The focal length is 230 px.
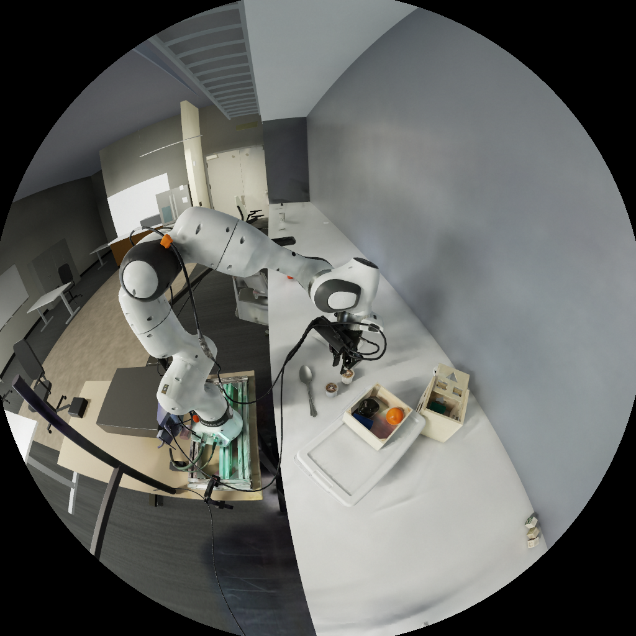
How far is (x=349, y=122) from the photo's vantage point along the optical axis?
1.359 metres

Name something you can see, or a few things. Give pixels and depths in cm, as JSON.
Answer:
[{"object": "wooden shape sorter lid", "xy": [441, 368], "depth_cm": 69.1}, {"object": "white storage box lid", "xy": [348, 454], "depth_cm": 50.0}]

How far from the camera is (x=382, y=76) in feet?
2.382

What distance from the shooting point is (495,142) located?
382 mm

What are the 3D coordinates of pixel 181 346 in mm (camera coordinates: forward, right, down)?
(459, -321, 66)

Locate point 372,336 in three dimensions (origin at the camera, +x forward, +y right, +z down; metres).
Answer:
(1.016, 0.253, 0.084)

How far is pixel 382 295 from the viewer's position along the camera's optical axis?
4.180ft

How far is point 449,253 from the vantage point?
77.8cm

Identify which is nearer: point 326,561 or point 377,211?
point 326,561

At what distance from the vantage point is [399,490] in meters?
0.495

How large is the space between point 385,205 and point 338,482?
4.546 feet

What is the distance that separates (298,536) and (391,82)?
6.365ft

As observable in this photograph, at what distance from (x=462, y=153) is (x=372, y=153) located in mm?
822

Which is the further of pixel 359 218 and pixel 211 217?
pixel 359 218

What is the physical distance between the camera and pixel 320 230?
228.5 cm

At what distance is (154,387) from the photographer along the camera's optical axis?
0.813 metres

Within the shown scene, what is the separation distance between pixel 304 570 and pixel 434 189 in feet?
4.554

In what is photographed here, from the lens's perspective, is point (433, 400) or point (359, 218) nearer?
point (433, 400)
